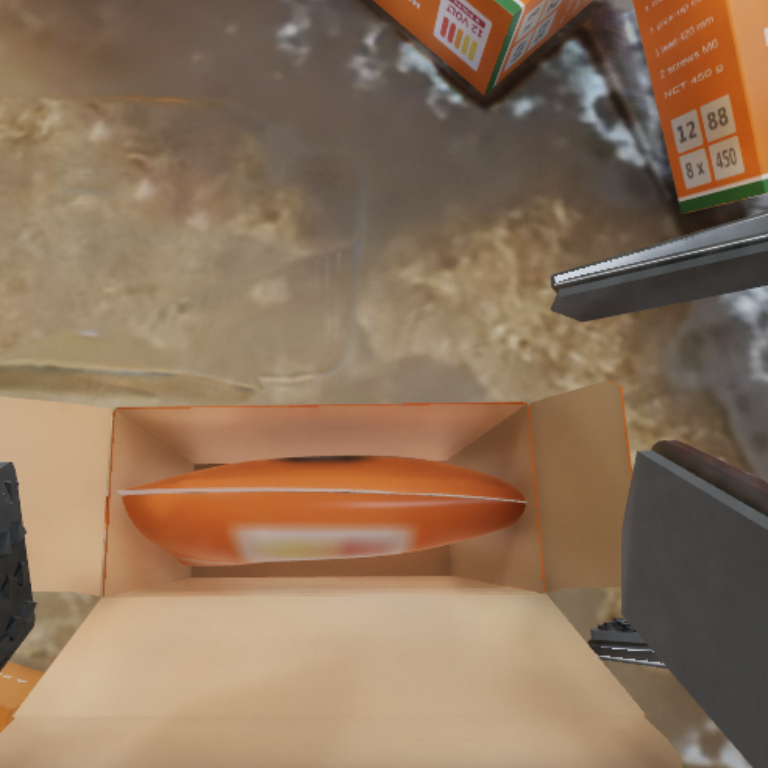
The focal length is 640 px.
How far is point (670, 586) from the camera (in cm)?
7.7
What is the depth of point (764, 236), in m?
0.141
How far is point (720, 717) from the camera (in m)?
0.068
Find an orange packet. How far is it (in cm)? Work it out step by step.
Position in the image: (356, 498)
Edge pixels: (131, 518), (522, 495)
Apparent size = sqrt((522 - 131)**2 + (518 - 495)**2) = 392 px
Physical size ~ 10.3 cm
Depth = focal length * physical size / apparent size = 640 * 10.3 / 392 = 16.8 cm
